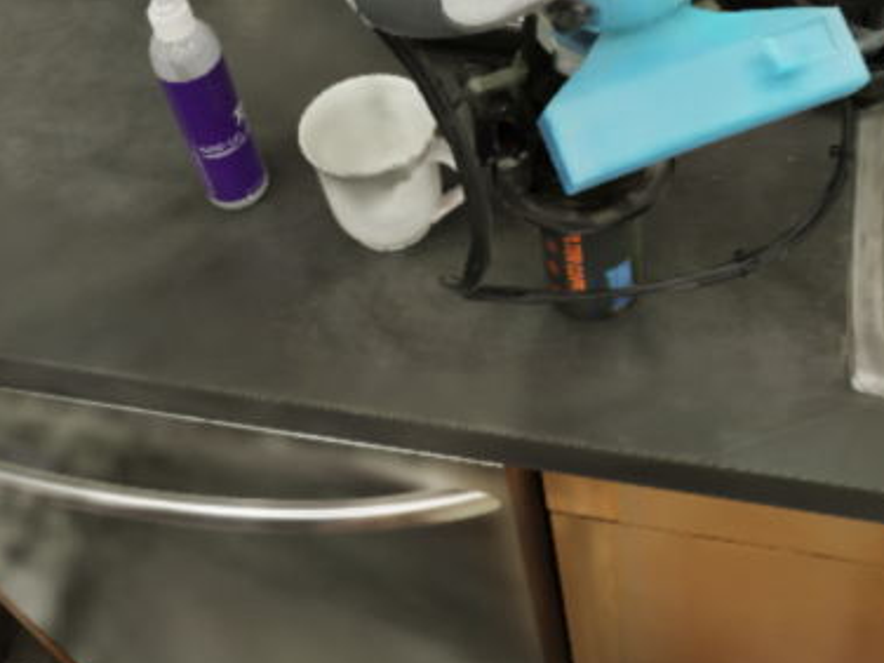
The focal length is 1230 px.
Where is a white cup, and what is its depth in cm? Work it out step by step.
Pixel: (351, 156)
Edge pixels: (342, 82), (420, 238)
Size in the image = √((420 − 342)² + (238 − 82)²) = 174 px
Actual size ≈ 11.7 cm
Distance from the camera = focal length × actual size ÷ size in the image = 1230 × 11.7 ÷ 174 = 82.7 cm
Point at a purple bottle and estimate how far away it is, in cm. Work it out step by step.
Pixel: (205, 88)
Edge pixels: (160, 85), (225, 60)
Size in the image = √((225 − 160)² + (85 − 60)²) = 70 px
Actual size ≈ 4.6 cm
Distance from the camera = focal length × actual size ÷ size in the image = 1230 × 4.6 ÷ 70 = 80.8 cm
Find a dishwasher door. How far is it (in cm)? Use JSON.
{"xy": [311, 560], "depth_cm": 98.1}
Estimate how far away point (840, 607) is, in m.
0.859
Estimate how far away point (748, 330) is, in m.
0.757
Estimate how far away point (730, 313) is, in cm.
76.8
